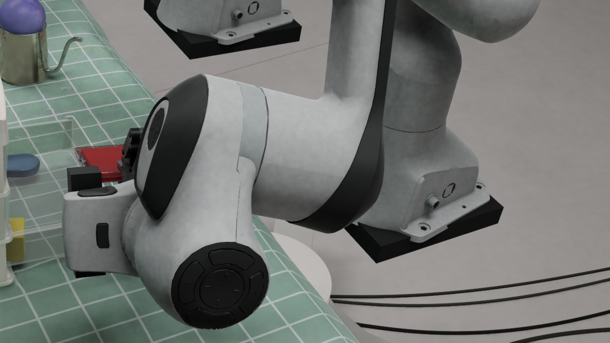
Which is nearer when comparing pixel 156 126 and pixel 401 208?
pixel 156 126

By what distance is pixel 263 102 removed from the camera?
0.677m

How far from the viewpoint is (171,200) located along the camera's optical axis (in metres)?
0.659

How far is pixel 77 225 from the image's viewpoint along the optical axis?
750mm

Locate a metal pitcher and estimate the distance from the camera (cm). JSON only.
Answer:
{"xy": [24, 54], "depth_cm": 128.4}

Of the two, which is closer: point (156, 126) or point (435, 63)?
point (156, 126)

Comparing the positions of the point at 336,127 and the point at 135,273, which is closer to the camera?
the point at 336,127

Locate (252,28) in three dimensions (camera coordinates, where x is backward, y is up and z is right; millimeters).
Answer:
(-1494, 229, -84)

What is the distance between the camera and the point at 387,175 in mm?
1112

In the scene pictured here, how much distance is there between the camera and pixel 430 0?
0.961 meters

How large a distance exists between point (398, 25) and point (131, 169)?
0.349m

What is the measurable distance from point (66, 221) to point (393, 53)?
442 millimetres

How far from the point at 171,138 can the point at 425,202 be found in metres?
0.554

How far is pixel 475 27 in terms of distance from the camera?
3.062 ft

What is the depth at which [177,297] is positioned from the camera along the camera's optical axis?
63.8cm

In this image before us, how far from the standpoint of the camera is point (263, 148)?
2.175 feet

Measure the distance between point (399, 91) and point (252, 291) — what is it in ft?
1.499

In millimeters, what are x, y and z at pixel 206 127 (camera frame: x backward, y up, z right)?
(-648, 31, -68)
